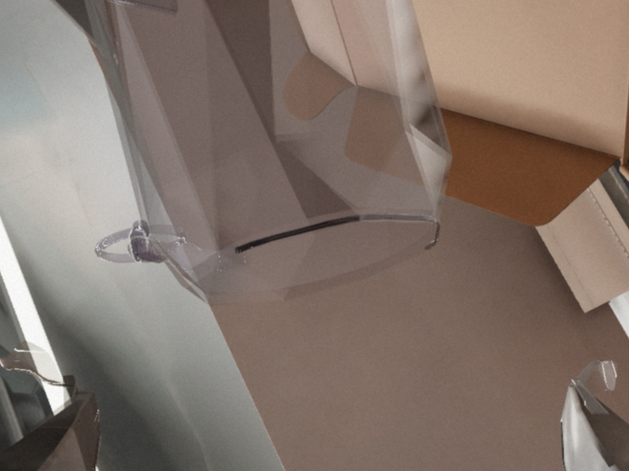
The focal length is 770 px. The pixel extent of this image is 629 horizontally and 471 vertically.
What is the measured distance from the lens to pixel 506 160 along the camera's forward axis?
1.495ft

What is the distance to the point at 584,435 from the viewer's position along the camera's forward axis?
0.418 ft

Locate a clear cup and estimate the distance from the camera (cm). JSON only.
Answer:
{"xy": [233, 127], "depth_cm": 15.2}

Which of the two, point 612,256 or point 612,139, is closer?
point 612,139

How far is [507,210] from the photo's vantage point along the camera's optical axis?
0.442 metres

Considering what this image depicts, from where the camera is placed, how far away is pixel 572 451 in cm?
13.5

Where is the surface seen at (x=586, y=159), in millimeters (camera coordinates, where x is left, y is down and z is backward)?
(-156, -44, -436)

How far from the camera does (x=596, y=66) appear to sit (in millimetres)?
388

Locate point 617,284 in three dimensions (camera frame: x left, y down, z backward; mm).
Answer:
(-258, 42, -646)

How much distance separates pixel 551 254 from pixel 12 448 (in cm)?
59.1

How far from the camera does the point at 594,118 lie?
0.417 m

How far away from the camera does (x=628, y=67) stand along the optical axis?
37.7cm

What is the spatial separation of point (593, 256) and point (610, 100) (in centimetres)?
28.2

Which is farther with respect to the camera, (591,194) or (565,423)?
(591,194)

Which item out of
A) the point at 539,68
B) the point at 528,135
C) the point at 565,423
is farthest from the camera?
the point at 528,135

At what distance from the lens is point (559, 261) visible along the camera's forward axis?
0.656 meters

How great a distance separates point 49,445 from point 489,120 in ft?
1.277
